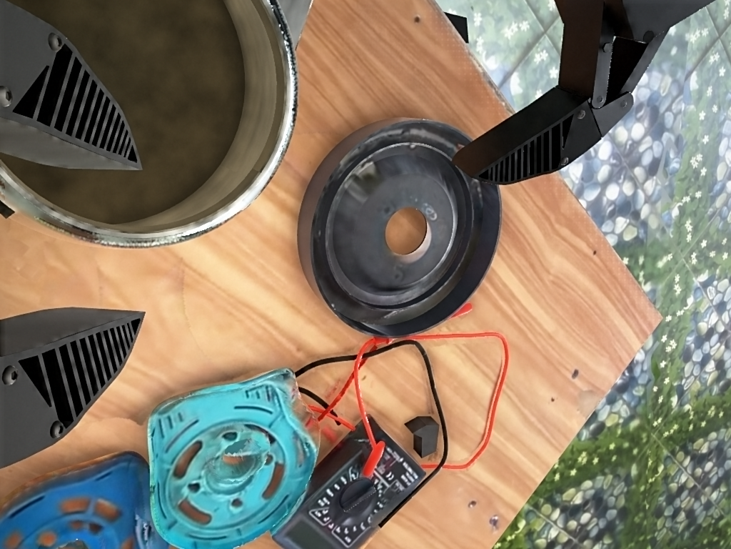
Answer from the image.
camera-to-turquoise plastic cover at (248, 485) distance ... 43.3 cm
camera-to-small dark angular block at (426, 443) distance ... 50.3 cm
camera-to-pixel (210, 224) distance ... 19.8 cm
